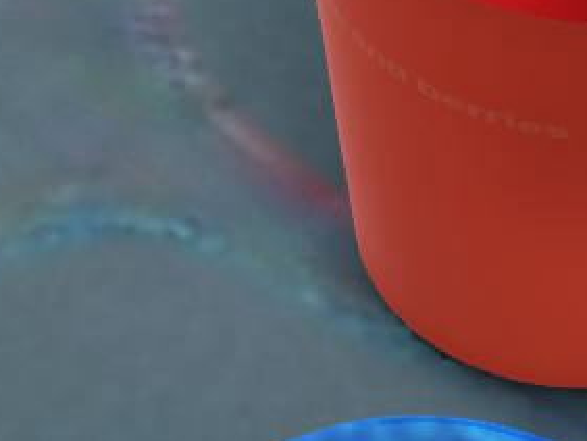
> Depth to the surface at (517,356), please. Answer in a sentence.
The z-distance from the camera to the surface at (517,356) is 48.9 cm.
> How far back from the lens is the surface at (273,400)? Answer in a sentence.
The distance between the lens and the surface at (273,400) is 49.6 cm.
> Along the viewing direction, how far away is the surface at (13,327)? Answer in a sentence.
As far as I can tell, the surface at (13,327) is 50.8 cm from the camera.
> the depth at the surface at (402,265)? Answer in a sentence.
The camera sees the surface at (402,265) at a depth of 48.8 cm.
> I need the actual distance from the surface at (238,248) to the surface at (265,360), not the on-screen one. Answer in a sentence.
The distance of the surface at (238,248) from the surface at (265,360) is about 2.8 cm.
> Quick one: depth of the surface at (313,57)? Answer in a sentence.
Seen from the camera, the surface at (313,57) lies at a depth of 55.4 cm.
